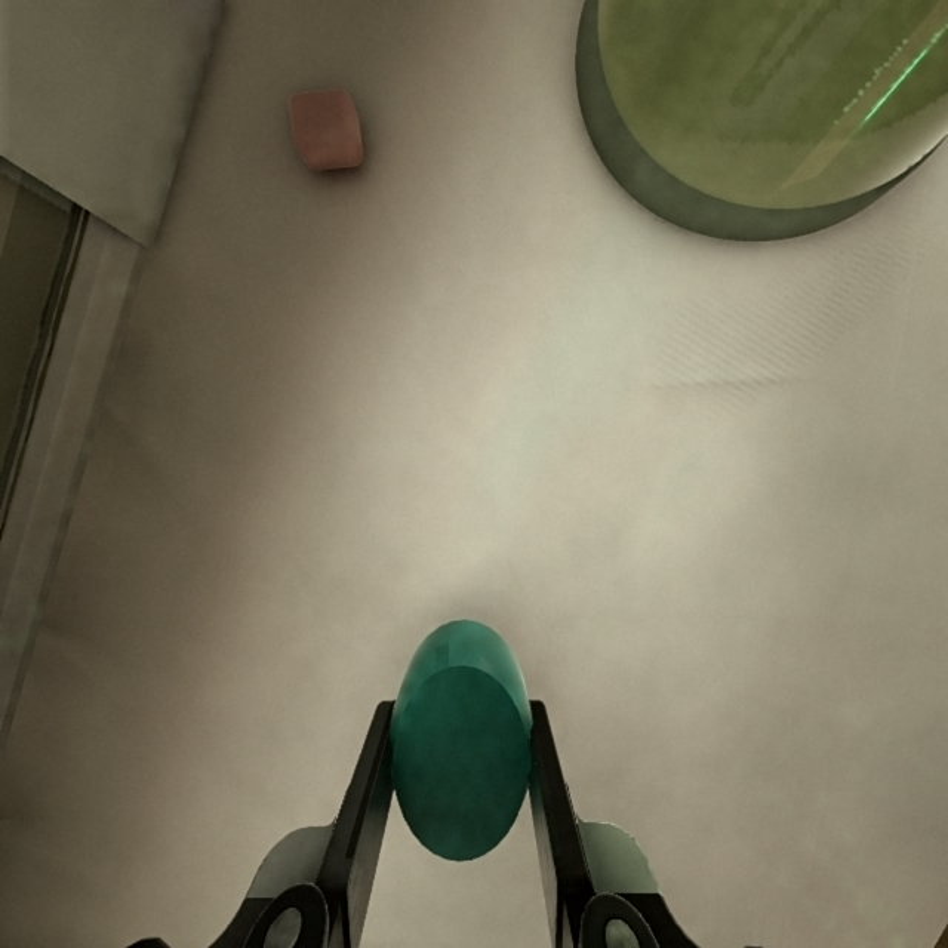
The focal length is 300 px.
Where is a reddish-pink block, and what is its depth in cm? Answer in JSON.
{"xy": [329, 138], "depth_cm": 10.1}
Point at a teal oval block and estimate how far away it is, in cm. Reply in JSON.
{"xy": [434, 732], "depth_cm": 7.7}
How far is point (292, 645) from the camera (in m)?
0.128
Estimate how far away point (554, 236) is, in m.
0.115
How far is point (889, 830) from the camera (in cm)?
13.7
